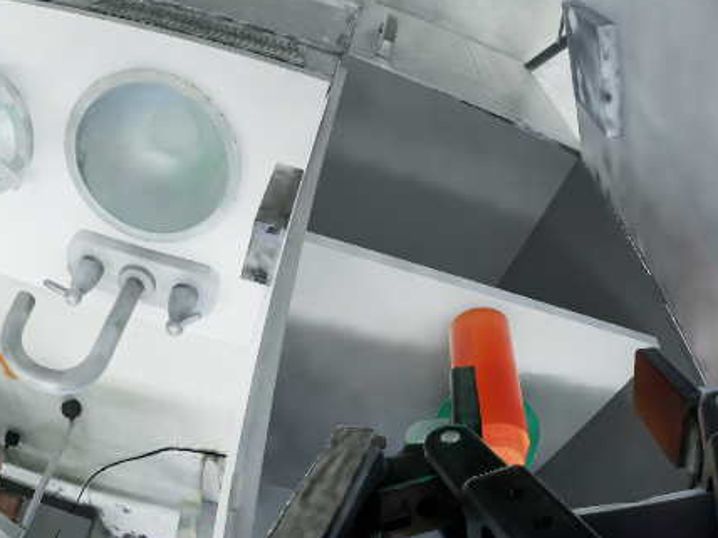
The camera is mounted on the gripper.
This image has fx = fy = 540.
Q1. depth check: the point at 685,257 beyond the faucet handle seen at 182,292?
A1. no

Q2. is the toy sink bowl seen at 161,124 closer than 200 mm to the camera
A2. no

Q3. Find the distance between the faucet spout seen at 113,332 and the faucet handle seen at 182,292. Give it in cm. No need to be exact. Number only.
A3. 8

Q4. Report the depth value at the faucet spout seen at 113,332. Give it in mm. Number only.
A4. 424

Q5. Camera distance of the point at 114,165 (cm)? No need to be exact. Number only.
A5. 47

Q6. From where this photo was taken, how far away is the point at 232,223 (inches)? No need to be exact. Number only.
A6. 18

